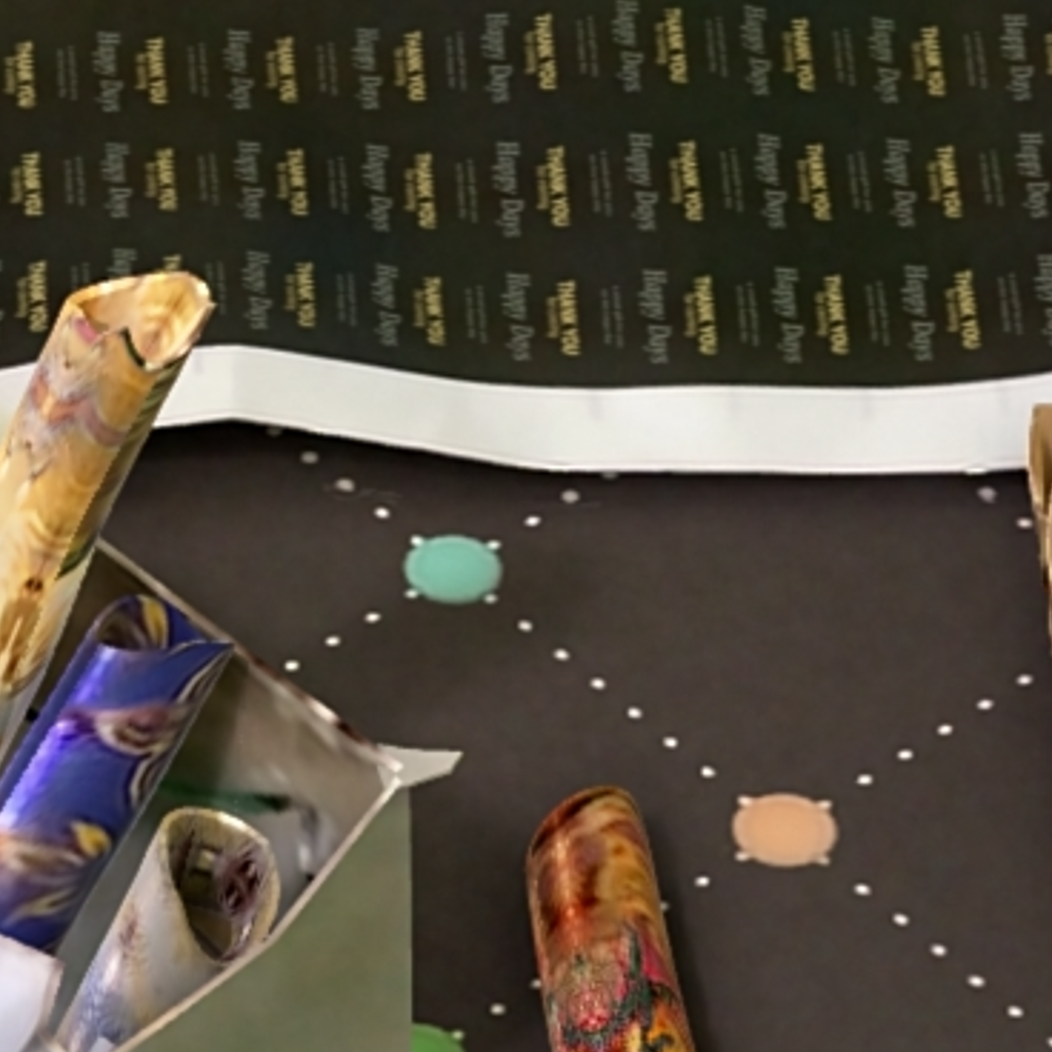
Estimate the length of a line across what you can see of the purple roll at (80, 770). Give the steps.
Real size ≈ 1.8 cm
Edge pixels: (25, 738), (144, 808)
Size in the image = √((144 - 25)² + (808 - 738)²) = 138 px
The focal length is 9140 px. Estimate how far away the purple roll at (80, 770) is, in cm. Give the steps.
Distance from the camera = focal length × real size / size in the image = 9140 × 1.8 / 138 = 119.2 cm
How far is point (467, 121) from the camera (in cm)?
136.7
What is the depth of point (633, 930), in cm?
122.4
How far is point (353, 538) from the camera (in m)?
1.307
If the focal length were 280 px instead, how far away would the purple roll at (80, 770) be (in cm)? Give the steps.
Distance from the camera = focal length × real size / size in the image = 280 × 1.8 / 138 = 3.7 cm
